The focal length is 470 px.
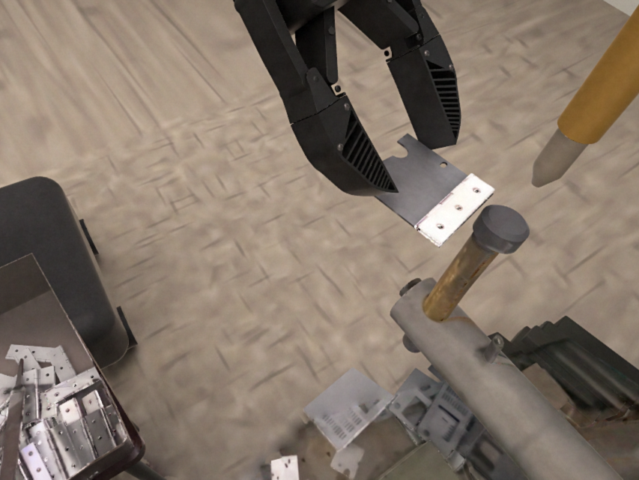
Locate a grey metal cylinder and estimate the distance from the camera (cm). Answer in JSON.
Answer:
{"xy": [515, 431], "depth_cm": 34.7}

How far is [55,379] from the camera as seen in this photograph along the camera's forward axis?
52.9cm

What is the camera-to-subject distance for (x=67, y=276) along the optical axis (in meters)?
0.920

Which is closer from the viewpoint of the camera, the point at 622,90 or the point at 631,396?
the point at 622,90

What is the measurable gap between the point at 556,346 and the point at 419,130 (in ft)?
3.412

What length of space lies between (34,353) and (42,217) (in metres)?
0.553

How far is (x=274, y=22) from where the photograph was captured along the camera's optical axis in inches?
8.68

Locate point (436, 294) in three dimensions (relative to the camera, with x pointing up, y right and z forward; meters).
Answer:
(-0.042, 0.090, 0.363)

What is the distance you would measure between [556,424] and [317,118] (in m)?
0.284

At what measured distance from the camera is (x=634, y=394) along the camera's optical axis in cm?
110.5

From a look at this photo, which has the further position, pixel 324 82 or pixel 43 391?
pixel 43 391

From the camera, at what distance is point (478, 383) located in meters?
0.361

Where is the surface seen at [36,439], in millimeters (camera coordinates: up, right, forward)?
(-209, -298, 480)

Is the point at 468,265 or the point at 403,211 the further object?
the point at 468,265

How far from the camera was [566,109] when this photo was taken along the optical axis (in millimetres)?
220

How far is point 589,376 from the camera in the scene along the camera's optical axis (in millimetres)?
1115

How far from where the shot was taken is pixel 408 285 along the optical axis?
41.9cm

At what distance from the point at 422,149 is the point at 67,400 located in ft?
1.560
